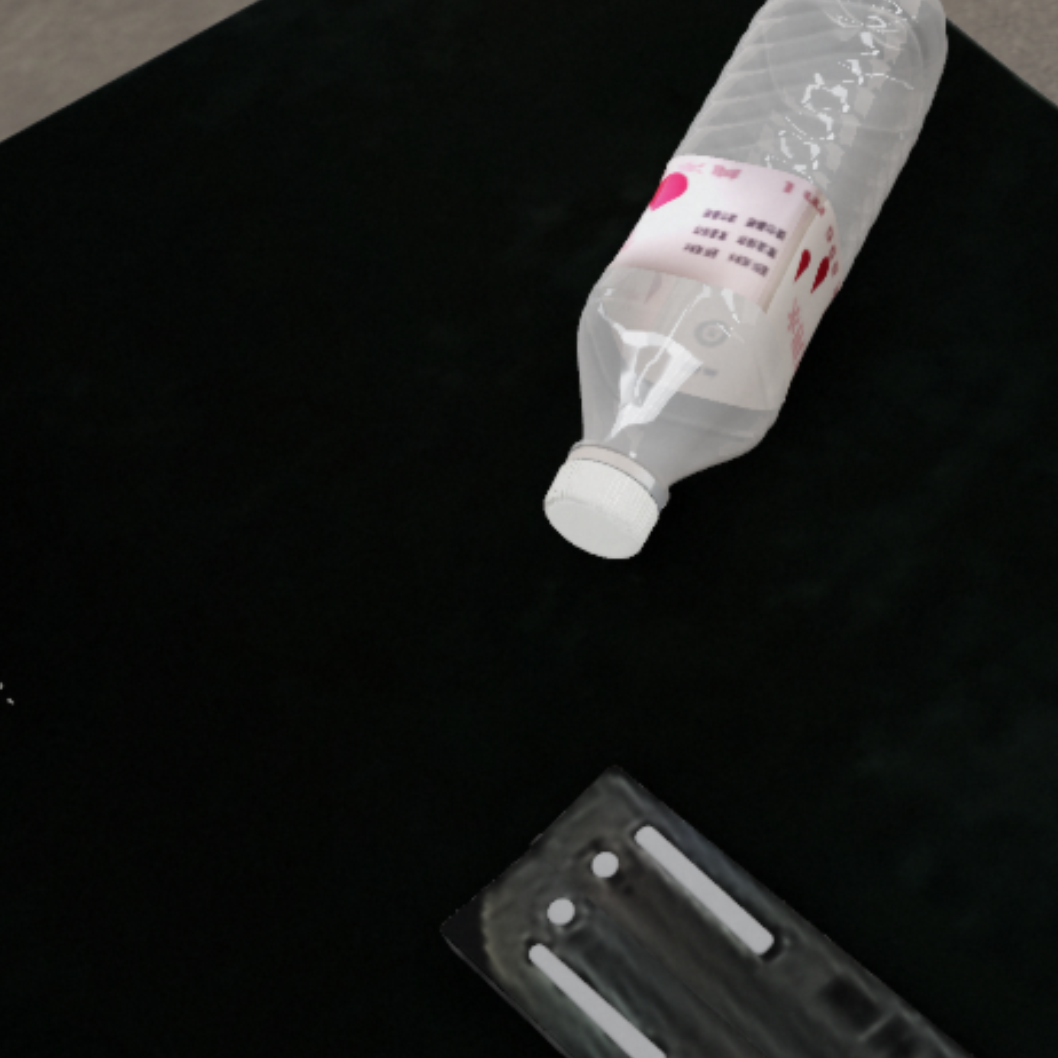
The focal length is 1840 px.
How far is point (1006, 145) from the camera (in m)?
0.627
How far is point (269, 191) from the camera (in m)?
0.689
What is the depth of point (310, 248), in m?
0.665
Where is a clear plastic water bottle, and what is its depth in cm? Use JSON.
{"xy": [752, 204], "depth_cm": 55.2}
